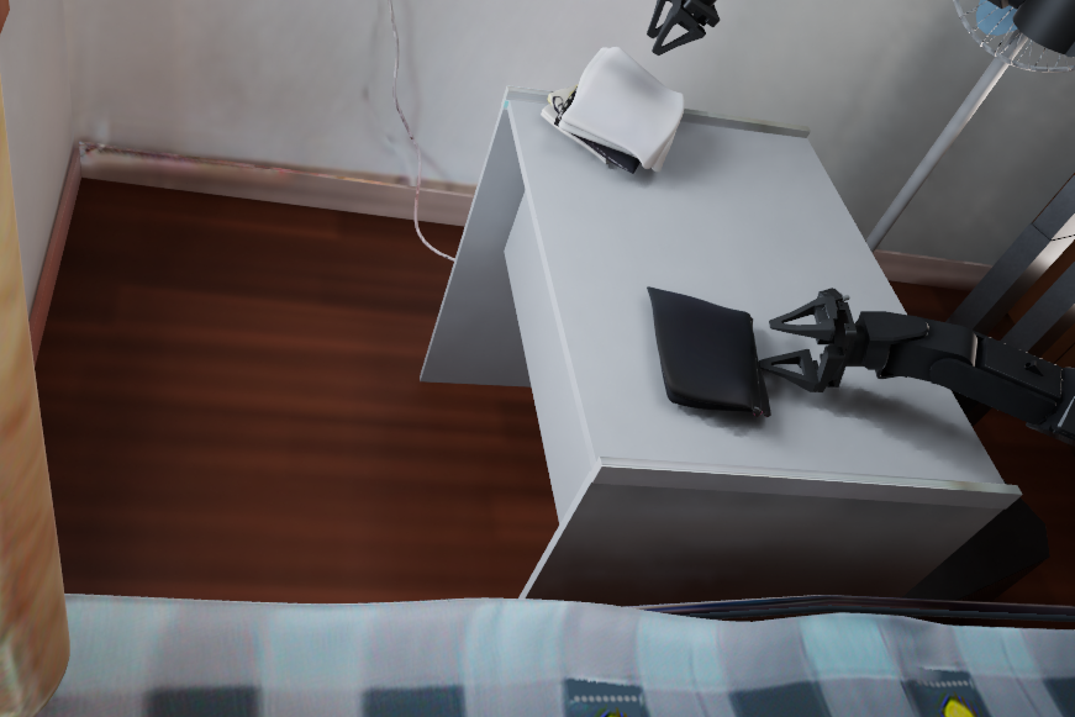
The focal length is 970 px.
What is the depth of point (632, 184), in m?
1.589
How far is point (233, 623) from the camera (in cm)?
105.3
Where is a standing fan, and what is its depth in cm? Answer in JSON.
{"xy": [987, 24], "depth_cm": 192.9}
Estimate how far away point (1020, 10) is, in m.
1.397
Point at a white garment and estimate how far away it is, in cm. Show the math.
Pixel: (607, 93)
Endpoints: (578, 83), (676, 128)
Apparent span = sqrt((676 - 578)**2 + (128 - 83)**2) = 108 px
Physical span ~ 17.5 cm
Distance = focal length * physical span / apparent span = 970 * 17.5 / 108 = 157.2 cm
